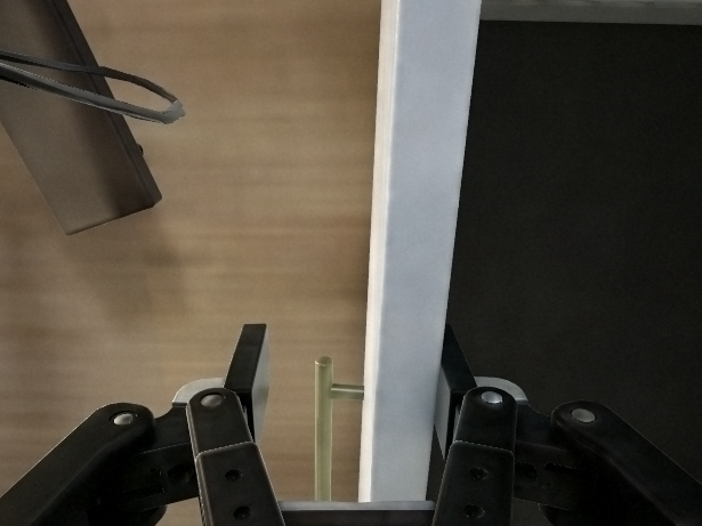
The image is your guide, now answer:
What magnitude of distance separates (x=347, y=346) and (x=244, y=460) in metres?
0.482

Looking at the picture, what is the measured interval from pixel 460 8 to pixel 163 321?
0.521m

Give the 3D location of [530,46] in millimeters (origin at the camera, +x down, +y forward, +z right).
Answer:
(-129, 343, 107)

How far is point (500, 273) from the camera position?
1.309 ft

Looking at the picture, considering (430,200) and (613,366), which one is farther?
(613,366)

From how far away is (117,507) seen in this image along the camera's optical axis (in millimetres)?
120

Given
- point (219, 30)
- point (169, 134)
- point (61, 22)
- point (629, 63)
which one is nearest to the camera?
point (629, 63)

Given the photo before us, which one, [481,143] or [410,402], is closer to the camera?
[410,402]

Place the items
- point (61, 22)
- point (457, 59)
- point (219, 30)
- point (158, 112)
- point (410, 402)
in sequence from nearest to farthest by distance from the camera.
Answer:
point (457, 59), point (410, 402), point (158, 112), point (61, 22), point (219, 30)

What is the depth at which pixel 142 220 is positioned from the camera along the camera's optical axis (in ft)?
1.755

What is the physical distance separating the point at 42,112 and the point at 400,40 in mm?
395

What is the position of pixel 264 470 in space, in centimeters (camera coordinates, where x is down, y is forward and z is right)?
(3.6, 9.7, -1.5)

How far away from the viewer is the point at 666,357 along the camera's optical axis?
0.420 m

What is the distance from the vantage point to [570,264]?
0.394 metres

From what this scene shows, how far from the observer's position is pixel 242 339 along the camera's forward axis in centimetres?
15.5

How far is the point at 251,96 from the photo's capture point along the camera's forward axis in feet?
1.606

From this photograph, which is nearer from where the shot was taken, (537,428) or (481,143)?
(537,428)

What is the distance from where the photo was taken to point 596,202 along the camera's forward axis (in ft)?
1.239

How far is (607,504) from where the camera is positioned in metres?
0.120

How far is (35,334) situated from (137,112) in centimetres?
44.9

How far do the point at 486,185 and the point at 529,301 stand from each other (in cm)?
9.3

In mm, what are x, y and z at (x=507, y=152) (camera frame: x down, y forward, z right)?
(-71, 367, 101)

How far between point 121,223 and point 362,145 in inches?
9.51
